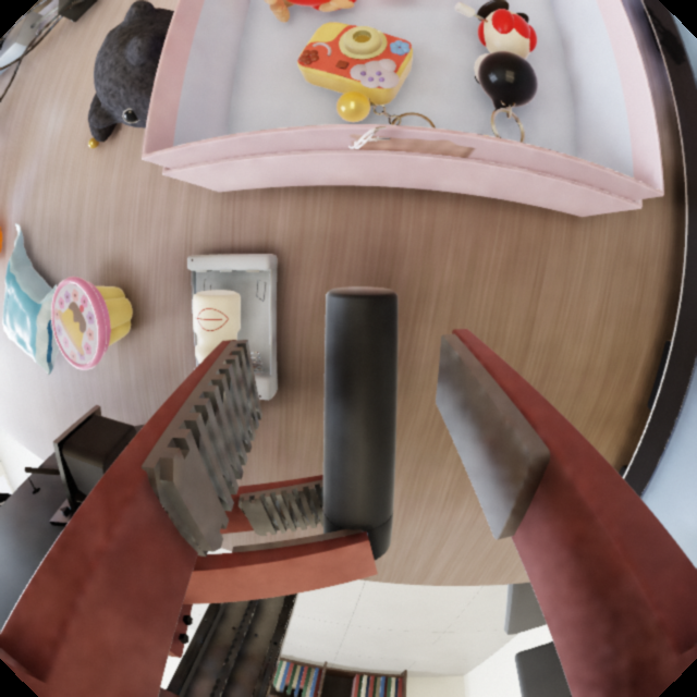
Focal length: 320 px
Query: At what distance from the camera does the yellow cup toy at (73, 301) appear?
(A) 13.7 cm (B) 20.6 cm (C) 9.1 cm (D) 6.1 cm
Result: (A) 13.7 cm
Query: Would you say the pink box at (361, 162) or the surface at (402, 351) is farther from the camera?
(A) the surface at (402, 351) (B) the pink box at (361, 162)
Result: (A) the surface at (402, 351)
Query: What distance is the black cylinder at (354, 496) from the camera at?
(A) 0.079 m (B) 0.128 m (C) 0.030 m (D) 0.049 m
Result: (A) 0.079 m
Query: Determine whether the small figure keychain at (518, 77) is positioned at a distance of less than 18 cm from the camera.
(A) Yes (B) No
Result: (A) Yes
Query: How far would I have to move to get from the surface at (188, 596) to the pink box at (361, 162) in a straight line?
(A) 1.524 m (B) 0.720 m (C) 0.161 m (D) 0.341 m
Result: (C) 0.161 m
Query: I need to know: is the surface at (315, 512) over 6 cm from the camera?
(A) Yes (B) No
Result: (A) Yes
